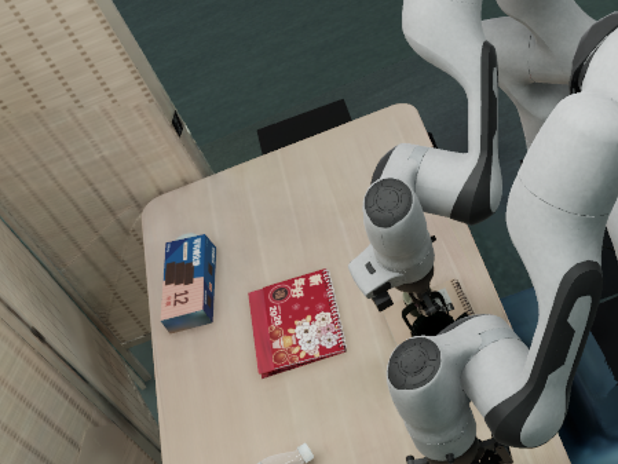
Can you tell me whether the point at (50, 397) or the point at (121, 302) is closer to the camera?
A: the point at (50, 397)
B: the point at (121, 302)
A
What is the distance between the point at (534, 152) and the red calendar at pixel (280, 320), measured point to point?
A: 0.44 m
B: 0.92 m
B
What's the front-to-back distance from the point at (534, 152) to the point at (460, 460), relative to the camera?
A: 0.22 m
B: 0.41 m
A
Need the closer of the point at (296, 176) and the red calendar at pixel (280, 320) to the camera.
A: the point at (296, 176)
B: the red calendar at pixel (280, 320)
B
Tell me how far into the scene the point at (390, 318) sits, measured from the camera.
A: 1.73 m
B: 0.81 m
A
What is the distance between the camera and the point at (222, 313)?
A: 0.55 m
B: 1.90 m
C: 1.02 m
B
